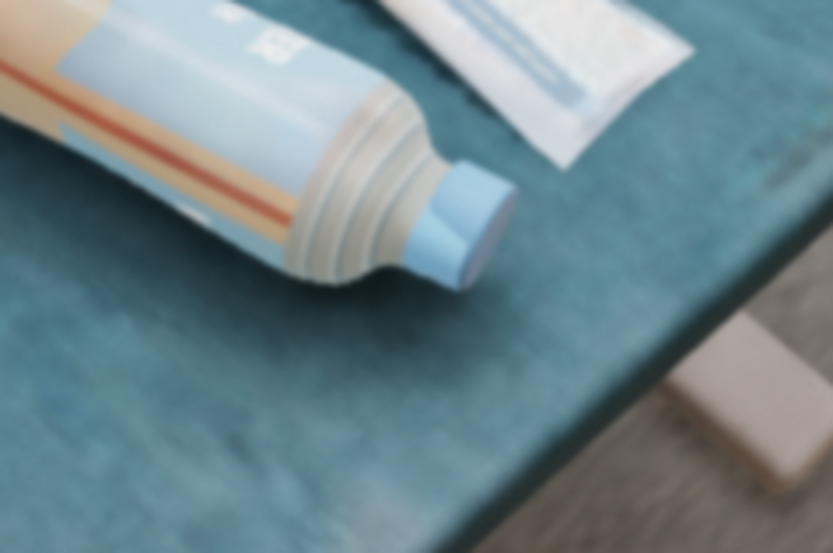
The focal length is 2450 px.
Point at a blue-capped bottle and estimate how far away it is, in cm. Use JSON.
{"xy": [180, 54], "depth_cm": 61.5}
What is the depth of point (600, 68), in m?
0.68
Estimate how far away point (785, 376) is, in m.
1.44
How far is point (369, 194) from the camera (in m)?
0.60
